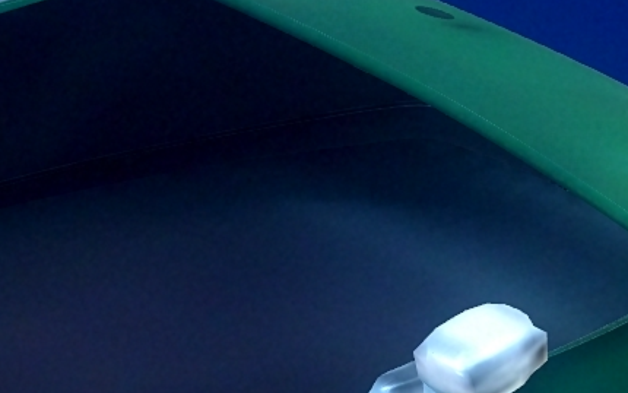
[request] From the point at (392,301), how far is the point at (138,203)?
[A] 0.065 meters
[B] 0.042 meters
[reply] B
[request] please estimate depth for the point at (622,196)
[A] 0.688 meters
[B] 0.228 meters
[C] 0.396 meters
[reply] A
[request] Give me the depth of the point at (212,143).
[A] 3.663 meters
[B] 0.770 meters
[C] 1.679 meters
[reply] B
